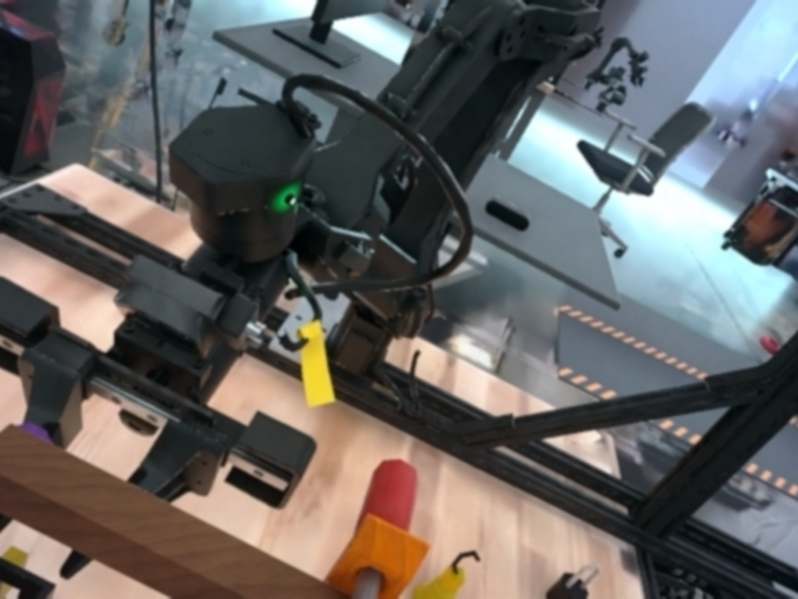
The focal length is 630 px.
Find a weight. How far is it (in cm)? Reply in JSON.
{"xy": [565, 585], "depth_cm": 54.4}
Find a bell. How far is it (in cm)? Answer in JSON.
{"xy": [427, 591], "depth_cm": 49.0}
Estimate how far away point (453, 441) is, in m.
0.646
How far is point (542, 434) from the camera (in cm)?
62.6
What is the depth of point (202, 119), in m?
0.315
